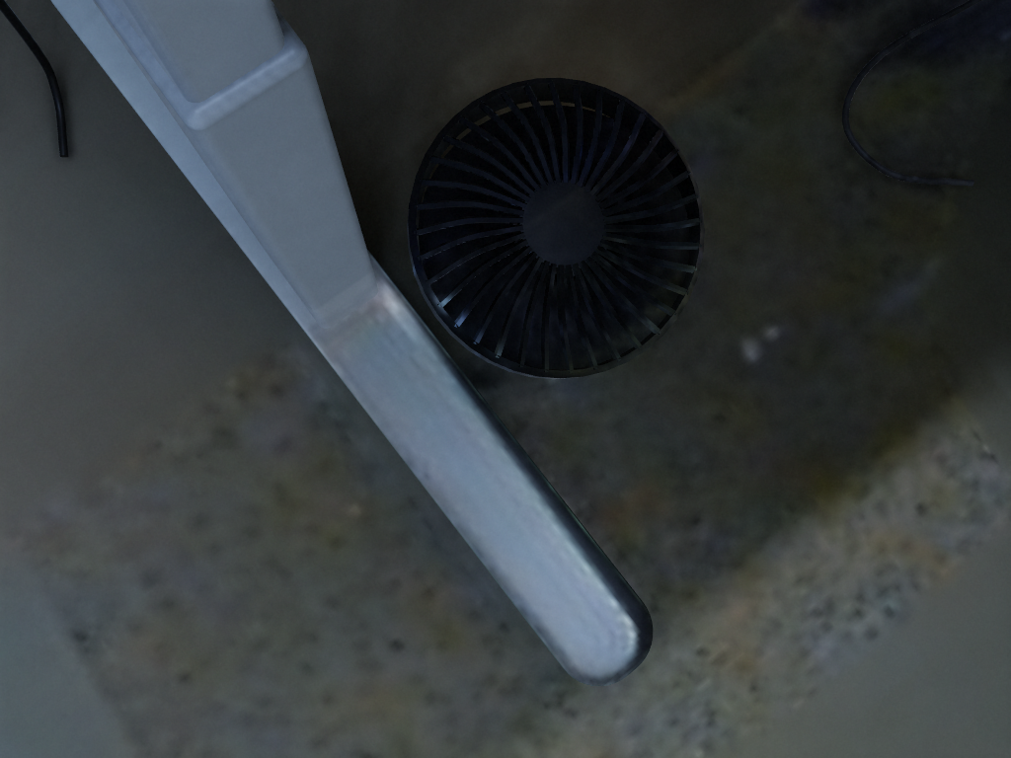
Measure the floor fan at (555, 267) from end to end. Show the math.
Actual size: about 20.6 cm
Endpoints: (555, 78), (555, 378)
Apparent size = 378 - 78 = 300 px
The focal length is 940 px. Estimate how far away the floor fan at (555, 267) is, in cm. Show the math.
Distance = focal length * actual size / apparent size = 940 * 20.6 / 300 = 64.5 cm
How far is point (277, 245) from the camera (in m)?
0.462
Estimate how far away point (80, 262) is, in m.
0.700
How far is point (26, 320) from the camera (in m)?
0.692
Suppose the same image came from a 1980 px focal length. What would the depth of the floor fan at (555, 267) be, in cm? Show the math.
Distance = focal length * actual size / apparent size = 1980 * 20.6 / 300 = 136.0 cm
